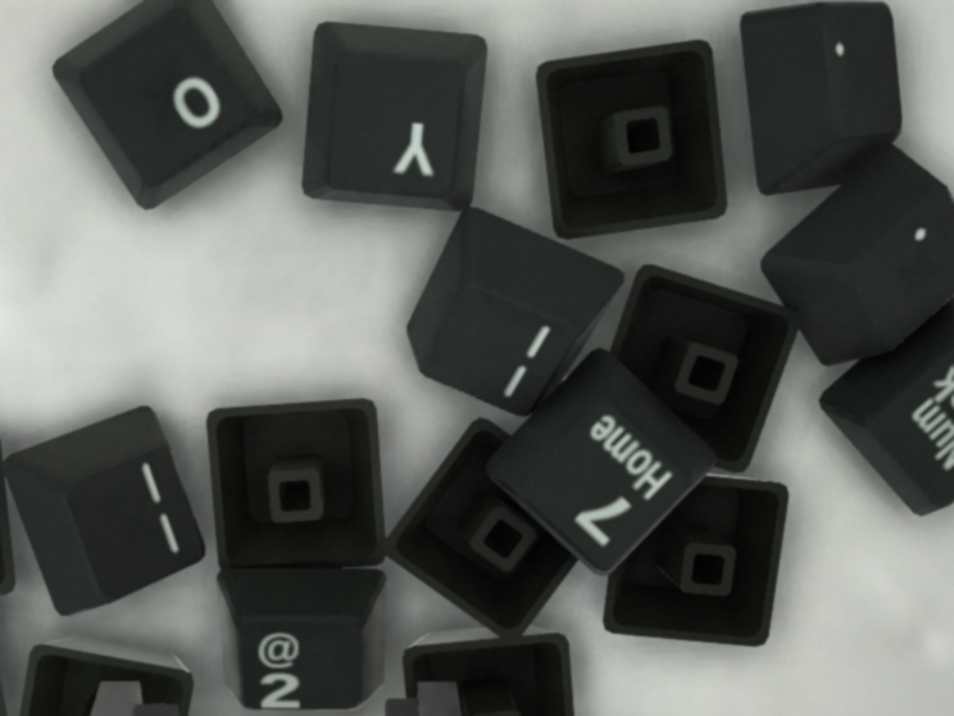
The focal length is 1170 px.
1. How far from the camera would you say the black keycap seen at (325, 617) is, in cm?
approx. 12.1 cm
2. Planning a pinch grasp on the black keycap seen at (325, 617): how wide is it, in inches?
approx. 0.7 in
